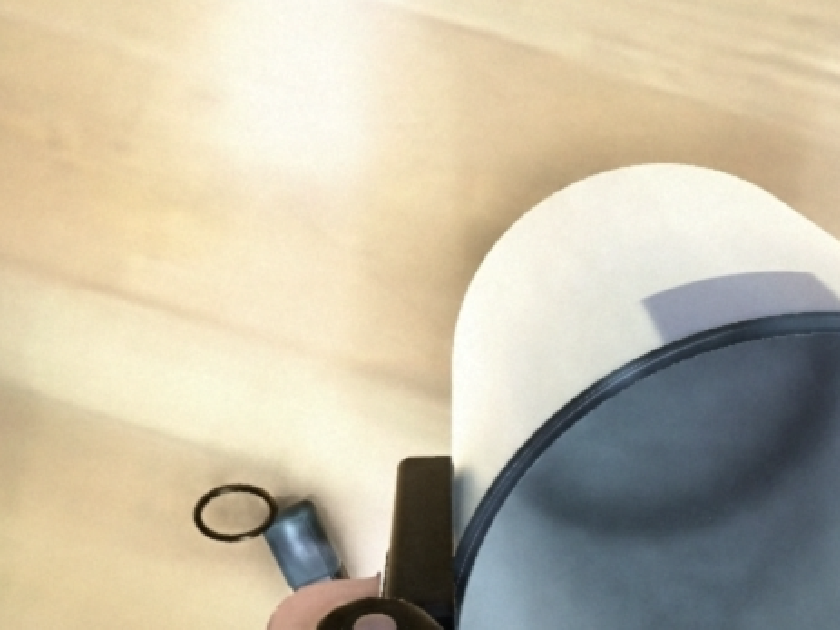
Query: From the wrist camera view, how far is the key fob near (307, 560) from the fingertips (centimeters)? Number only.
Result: 12.0
